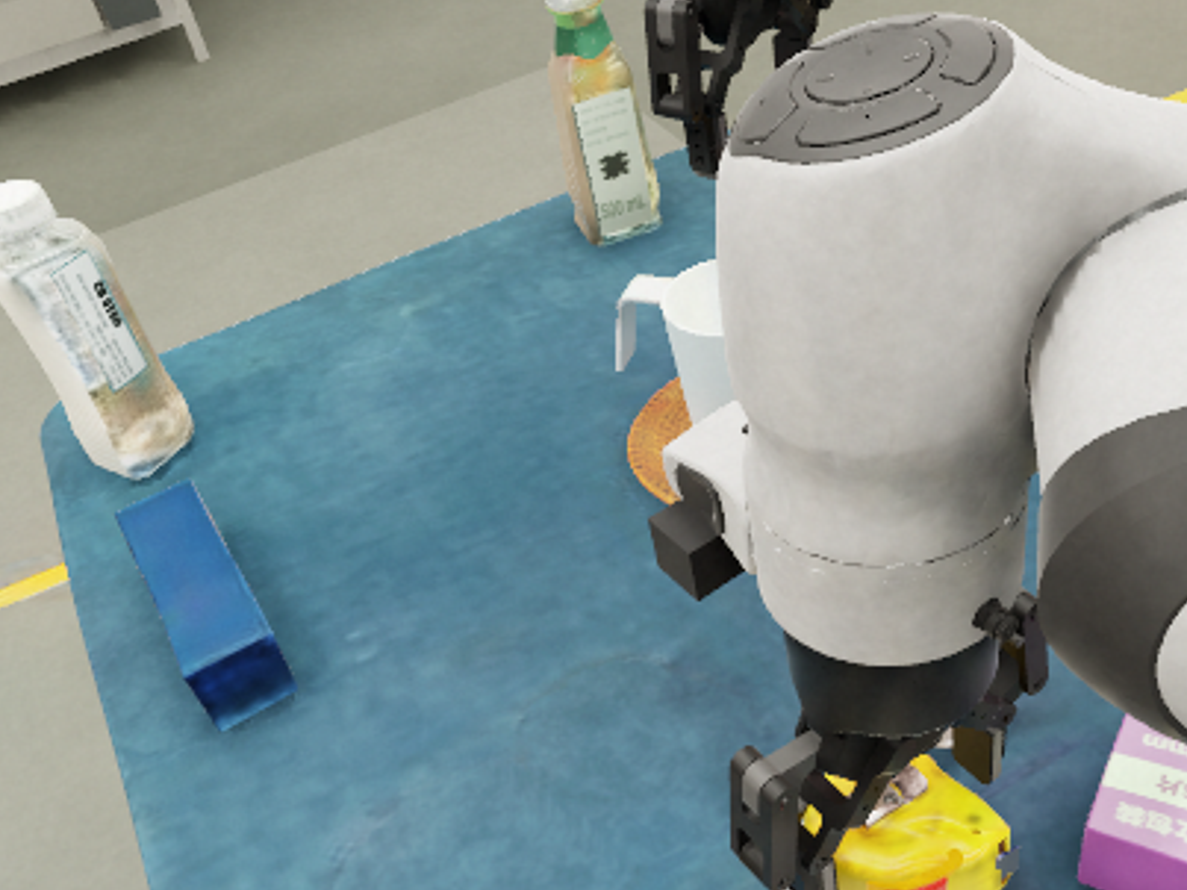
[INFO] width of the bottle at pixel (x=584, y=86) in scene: 6.7 cm
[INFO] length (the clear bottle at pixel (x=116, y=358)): 17.4 cm
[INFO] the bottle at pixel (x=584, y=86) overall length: 17.6 cm
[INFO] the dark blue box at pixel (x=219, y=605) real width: 4.9 cm
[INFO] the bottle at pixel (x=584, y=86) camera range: 93.2 cm
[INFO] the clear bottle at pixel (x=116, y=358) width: 6.9 cm
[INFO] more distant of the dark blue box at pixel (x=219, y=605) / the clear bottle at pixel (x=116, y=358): the clear bottle
